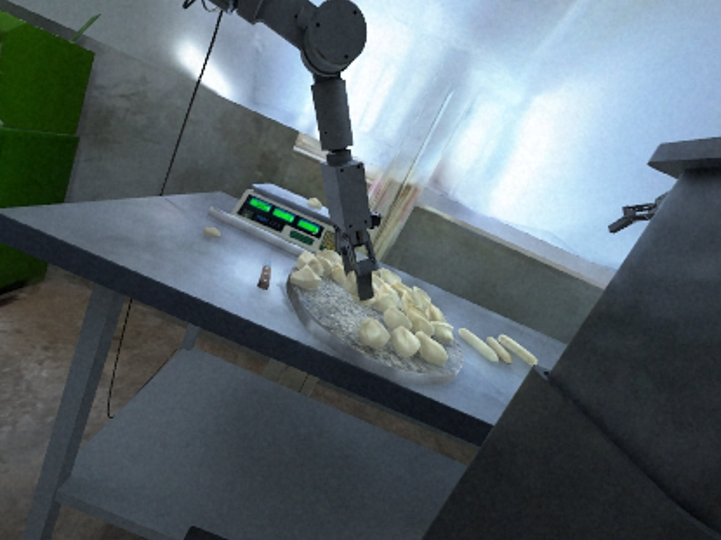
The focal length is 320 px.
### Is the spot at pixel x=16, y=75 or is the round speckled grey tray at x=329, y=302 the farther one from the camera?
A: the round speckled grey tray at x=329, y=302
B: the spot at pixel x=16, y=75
B

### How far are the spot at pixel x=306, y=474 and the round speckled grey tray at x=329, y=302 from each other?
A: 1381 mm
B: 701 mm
B

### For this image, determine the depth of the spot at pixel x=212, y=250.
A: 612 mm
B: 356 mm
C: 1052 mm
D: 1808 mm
A

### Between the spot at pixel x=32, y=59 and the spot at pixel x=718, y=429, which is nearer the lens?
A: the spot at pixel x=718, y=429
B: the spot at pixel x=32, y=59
A

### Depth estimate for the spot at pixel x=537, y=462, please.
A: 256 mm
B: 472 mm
A

